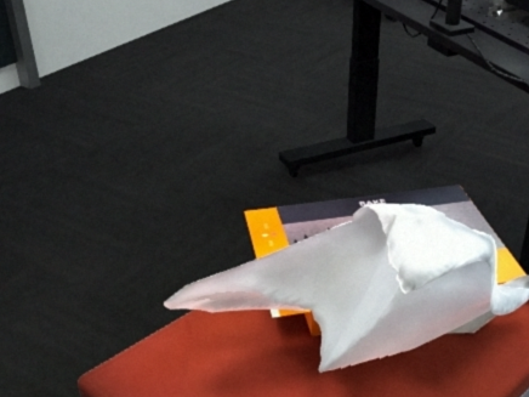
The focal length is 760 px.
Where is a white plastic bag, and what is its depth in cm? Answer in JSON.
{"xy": [411, 294], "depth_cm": 75.2}
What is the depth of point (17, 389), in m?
1.65
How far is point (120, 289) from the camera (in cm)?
194.0
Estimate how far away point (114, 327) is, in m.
1.82
